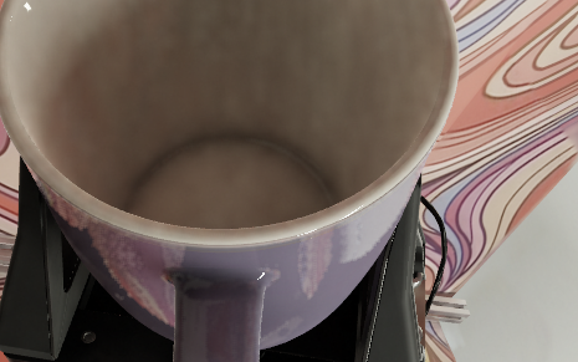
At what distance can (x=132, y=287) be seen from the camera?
123mm

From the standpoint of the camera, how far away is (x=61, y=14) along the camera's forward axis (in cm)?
13.7

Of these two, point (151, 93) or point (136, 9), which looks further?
point (151, 93)

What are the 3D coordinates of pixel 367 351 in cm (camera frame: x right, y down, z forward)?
(2.1, 4.6, 16.6)

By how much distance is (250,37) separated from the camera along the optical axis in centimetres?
17.6

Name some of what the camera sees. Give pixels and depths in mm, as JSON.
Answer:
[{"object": "purple mug", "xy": [157, 47], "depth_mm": 171}]

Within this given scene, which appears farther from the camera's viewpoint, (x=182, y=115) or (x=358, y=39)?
(x=182, y=115)

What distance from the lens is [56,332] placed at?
0.578 feet

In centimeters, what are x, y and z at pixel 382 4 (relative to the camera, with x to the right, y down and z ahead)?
(2.0, -3.8, 14.4)

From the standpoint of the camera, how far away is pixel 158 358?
0.610ft

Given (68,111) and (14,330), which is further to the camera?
(14,330)

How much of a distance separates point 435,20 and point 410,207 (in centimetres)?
4.1

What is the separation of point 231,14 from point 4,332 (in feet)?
0.364

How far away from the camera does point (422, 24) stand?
0.132 meters

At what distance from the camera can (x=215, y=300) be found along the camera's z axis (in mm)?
105

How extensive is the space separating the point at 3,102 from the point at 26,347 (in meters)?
0.098

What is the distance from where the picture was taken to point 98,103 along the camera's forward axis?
0.540 ft
